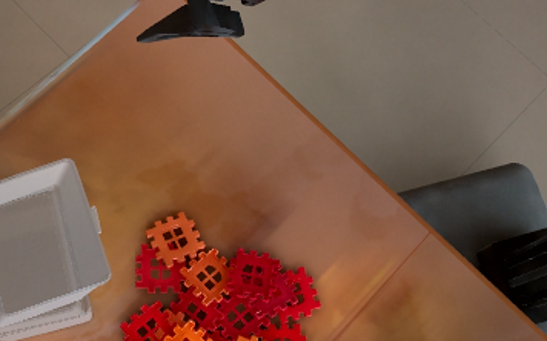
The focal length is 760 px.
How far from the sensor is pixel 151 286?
82.7 cm

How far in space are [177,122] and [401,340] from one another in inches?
14.06

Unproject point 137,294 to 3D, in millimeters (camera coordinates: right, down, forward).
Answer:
(-148, 135, 825)

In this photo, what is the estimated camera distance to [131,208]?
2.799 feet

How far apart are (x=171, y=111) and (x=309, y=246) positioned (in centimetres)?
22.8

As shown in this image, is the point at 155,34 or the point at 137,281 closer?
the point at 155,34

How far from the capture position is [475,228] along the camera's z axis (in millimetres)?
1494

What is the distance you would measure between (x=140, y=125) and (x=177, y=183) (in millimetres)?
84

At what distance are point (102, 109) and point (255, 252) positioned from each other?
248mm

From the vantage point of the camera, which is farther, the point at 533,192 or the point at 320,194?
the point at 533,192

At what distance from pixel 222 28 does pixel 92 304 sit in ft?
1.322

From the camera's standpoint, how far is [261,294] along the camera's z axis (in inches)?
32.37

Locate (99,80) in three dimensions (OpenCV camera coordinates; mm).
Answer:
(-208, -107, 896)

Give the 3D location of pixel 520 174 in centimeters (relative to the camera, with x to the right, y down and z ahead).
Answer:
(49.6, 0.7, 154.4)

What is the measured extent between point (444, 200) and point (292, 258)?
28.21 inches

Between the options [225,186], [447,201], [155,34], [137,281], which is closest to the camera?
[155,34]

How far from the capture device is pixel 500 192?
1.525 m

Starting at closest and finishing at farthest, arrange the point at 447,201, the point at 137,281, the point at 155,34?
the point at 155,34, the point at 137,281, the point at 447,201

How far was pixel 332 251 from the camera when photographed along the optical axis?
0.870 meters

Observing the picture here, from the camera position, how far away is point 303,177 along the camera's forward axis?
893 millimetres

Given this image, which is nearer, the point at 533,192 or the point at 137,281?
the point at 137,281

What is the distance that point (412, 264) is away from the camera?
0.878m

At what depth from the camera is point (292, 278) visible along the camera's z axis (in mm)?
847
